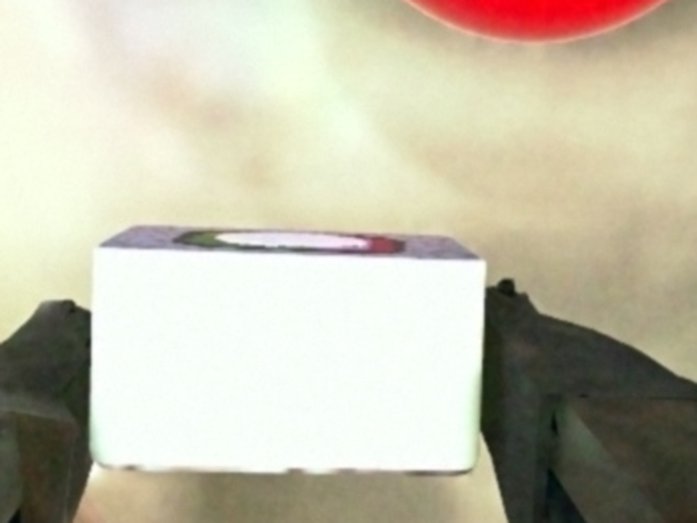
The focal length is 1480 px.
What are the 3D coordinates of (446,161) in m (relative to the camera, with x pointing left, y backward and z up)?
(-0.013, -0.202, 0.014)

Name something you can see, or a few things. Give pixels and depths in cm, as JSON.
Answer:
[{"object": "white block", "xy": [343, 347], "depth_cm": 13.8}]

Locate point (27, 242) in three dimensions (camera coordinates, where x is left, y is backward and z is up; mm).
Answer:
(44, -200, 3)

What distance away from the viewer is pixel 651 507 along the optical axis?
107mm

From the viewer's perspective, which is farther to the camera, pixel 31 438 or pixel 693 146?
pixel 693 146

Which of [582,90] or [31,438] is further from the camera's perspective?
[582,90]

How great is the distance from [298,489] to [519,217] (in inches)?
1.89

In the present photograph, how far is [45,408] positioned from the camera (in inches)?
5.45

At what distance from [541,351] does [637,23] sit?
0.250ft

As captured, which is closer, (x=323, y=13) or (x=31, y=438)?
(x=31, y=438)

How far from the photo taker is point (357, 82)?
20.0cm

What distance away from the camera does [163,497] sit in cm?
20.4

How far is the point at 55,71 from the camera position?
19.8 cm

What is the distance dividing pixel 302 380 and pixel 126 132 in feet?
0.238

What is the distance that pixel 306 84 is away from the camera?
0.200 metres

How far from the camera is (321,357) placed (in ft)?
0.452

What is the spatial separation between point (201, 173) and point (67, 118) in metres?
0.019

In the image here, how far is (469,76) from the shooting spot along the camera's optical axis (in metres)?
0.201
